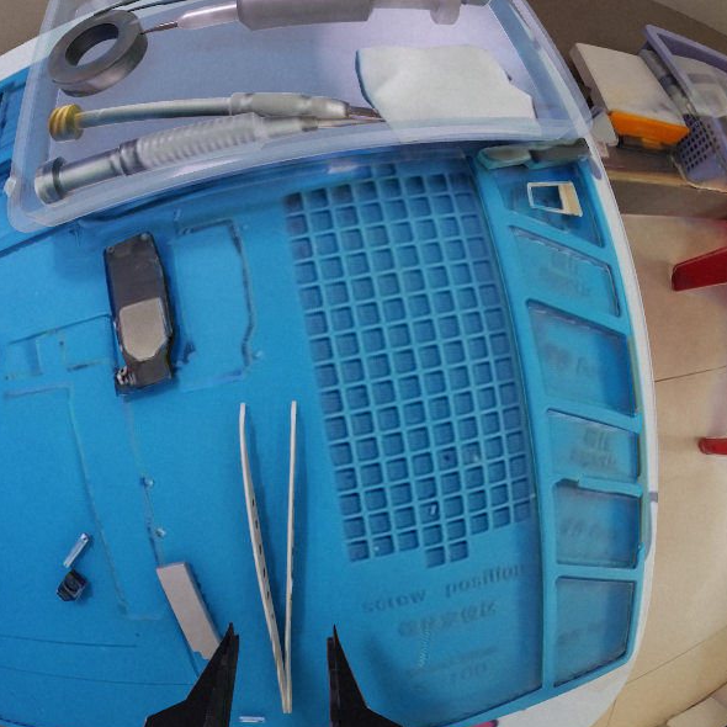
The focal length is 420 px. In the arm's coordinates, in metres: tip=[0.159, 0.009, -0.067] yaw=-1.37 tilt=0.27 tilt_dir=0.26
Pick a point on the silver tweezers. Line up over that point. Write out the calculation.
Silver tweezers: at (251, 504)
Where the gripper would land: (288, 593)
Offset right in the picture: about -0.010 m
Offset up in the picture: about 0.027 m
Picture right, in the arm's axes = (cos(yaw), sin(yaw)) = (cos(-1.37), sin(-1.37)) = (0.199, -0.980)
Picture up, in the arm's axes = (-sin(yaw), cos(yaw)) = (0.980, 0.199)
Move = offset right * picture right + offset up * picture up = -0.010 * (0.199, -0.980) + 0.027 * (0.980, 0.199) = (0.024, 0.015) m
Goal = tip + move = (0.159, 0.009) + (0.024, 0.015) = (0.183, 0.024) m
Length of the move = sqrt(0.024^2 + 0.015^2) = 0.028 m
Lined up before the move (within 0.02 m)? 0.028 >= 0.02, so no
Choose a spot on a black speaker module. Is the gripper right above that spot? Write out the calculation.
Black speaker module: at (147, 295)
Where the gripper would land: (288, 593)
Offset right in the picture: about -0.043 m
Offset up in the picture: about 0.089 m
Picture right, in the arm's axes = (cos(yaw), sin(yaw)) = (cos(-1.37), sin(-1.37)) = (0.199, -0.980)
Picture up, in the arm's axes = (-sin(yaw), cos(yaw)) = (0.980, 0.199)
Move = offset right * picture right + offset up * picture up = -0.043 * (0.199, -0.980) + 0.089 * (0.980, 0.199) = (0.079, 0.060) m
Goal = tip + move = (0.159, 0.009) + (0.079, 0.060) = (0.238, 0.069) m
Length of the move = sqrt(0.079^2 + 0.060^2) = 0.099 m
Lined up (within 0.02 m)? 0.099 >= 0.02, so no
